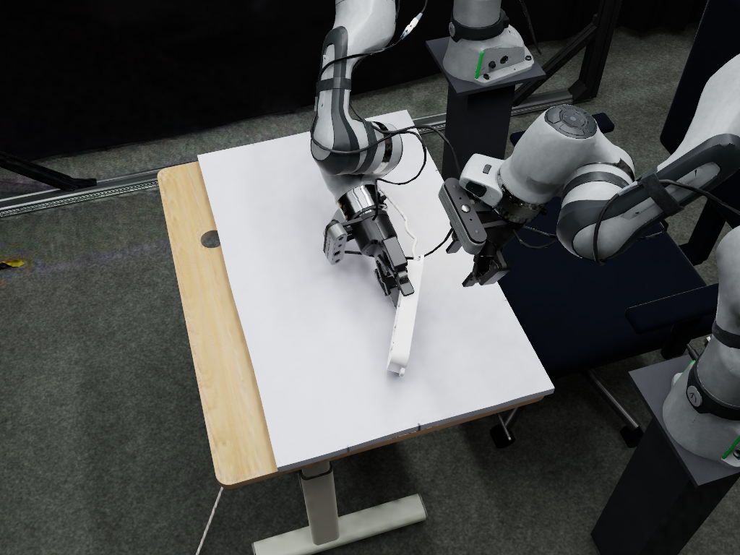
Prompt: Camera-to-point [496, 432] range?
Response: 2.04 m

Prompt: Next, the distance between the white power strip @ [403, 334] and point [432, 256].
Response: 0.28 m

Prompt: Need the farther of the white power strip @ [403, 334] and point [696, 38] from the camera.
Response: point [696, 38]

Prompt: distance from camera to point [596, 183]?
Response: 1.05 m

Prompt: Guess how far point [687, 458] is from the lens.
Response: 1.29 m

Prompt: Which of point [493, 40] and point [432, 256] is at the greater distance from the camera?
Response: point [493, 40]

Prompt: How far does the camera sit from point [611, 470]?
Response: 2.02 m

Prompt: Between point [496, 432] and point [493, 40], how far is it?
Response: 0.98 m

